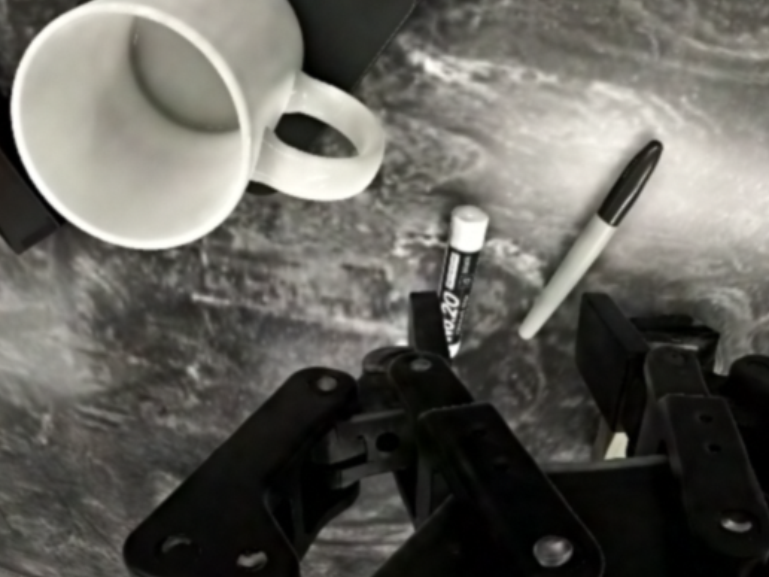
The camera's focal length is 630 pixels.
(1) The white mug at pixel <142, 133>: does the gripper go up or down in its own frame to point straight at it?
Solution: Move the gripper up.
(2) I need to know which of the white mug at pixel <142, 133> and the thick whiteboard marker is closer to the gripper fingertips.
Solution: My pick is the thick whiteboard marker.
